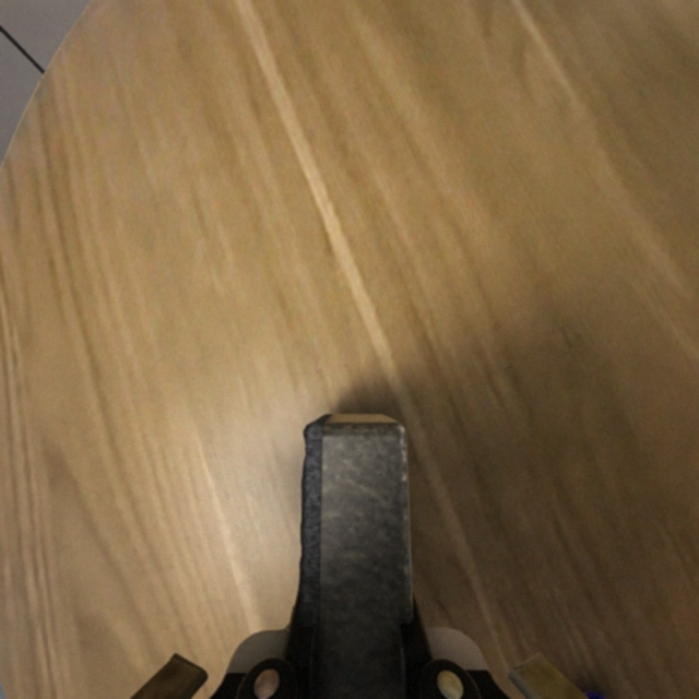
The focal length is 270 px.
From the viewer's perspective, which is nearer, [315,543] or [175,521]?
[315,543]

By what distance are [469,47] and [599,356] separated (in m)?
0.21

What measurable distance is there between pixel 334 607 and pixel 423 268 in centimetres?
14.8

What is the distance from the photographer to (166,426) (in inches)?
5.58

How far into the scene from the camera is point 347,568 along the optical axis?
0.230 ft

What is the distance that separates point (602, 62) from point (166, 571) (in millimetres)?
388

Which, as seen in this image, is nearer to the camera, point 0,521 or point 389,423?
point 389,423

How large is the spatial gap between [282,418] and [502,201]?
6.99 inches

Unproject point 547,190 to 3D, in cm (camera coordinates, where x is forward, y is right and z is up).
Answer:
(15.9, 11.7, 9.4)

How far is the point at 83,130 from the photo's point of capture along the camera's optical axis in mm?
170

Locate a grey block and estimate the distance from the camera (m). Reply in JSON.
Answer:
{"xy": [336, 590], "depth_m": 0.069}

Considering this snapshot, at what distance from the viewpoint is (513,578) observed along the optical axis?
5.06 inches

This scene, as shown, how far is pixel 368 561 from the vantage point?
2.78 inches

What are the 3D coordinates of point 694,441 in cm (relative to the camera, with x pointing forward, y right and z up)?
(13.6, 17.5, -4.7)

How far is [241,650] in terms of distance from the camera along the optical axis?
2.57 inches

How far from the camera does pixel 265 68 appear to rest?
175 millimetres

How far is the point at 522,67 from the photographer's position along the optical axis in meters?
0.17

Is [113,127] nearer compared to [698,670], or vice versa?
[698,670]
